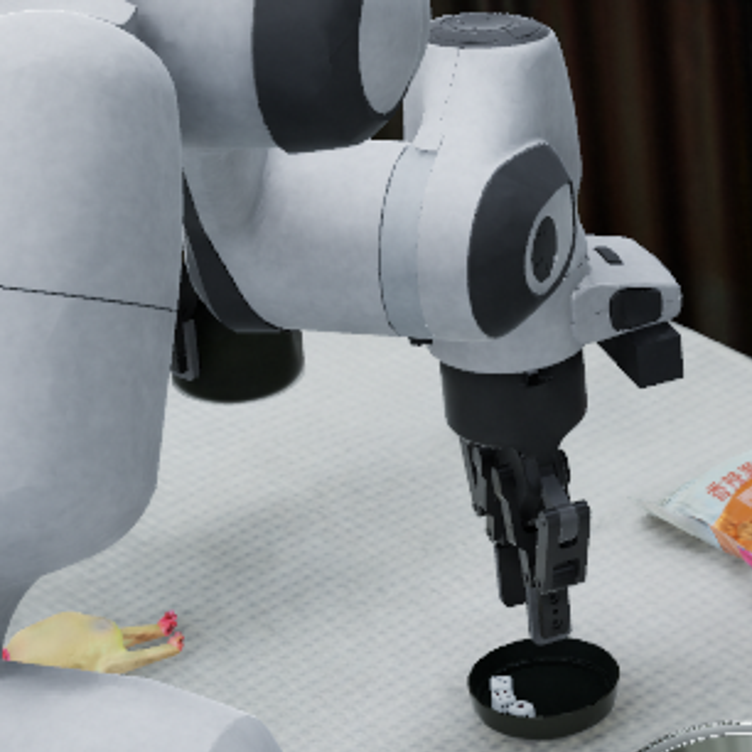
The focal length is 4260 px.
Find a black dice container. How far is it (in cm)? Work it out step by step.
Location: (559, 694)
Edges: (469, 694), (618, 686)
Size in pixels = sqrt((618 - 469)**2 + (694 - 686)**2) = 149 px
Actual size ~ 8.4 cm
Distance = focal length * actual size / size in pixels = 4260 * 8.4 / 149 = 240.2 cm
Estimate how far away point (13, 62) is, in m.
1.582
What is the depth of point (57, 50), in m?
1.585
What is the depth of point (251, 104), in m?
1.659
